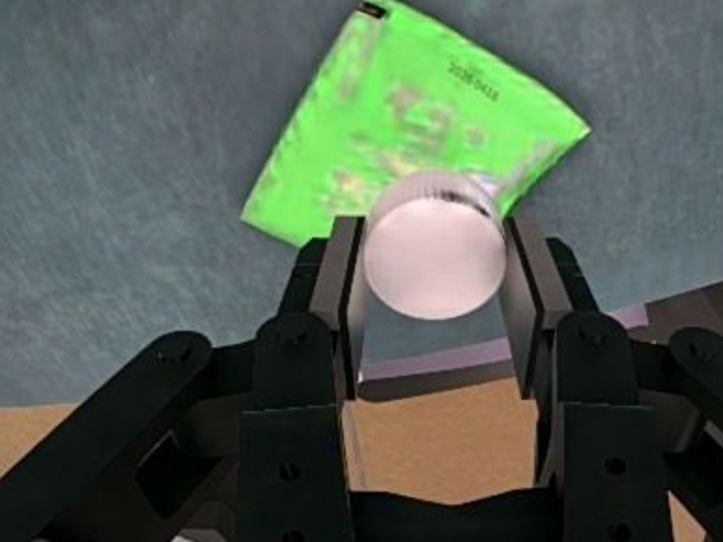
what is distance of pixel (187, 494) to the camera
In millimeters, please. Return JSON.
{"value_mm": 83}

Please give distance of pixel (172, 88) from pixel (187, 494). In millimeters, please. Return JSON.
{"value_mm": 151}

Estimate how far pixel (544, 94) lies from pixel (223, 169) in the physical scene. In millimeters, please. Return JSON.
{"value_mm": 121}

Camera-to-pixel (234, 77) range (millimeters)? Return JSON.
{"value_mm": 184}

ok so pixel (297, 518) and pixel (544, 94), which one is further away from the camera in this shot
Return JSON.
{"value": "pixel (544, 94)"}

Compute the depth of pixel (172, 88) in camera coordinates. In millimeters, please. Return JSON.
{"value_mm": 187}

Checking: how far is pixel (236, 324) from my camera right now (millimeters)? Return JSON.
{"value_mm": 247}

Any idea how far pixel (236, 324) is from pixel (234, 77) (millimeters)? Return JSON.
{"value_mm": 112}

